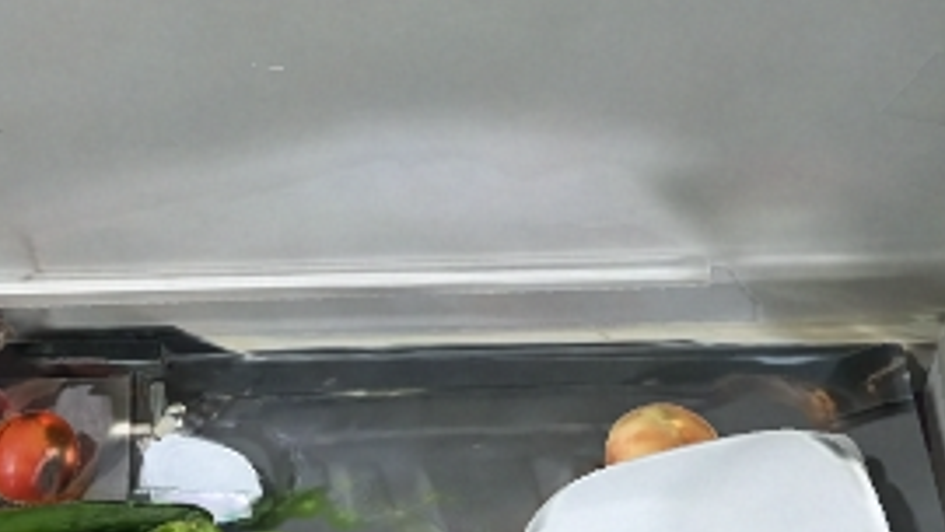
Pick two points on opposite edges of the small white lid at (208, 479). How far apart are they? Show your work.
Actual size ≈ 9.0 cm
Edges: (143, 454), (258, 498)
Size in pixels = √((258 - 143)² + (498 - 454)²) = 123 px
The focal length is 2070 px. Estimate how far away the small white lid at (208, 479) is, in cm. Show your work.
Distance = focal length · actual size / size in pixels = 2070 · 9.0 / 123 = 151.5 cm
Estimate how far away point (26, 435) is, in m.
1.412
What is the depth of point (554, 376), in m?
1.533
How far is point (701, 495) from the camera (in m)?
1.371
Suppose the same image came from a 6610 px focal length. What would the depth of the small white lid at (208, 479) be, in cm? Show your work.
Distance = focal length · actual size / size in pixels = 6610 · 9.0 / 123 = 483.7 cm
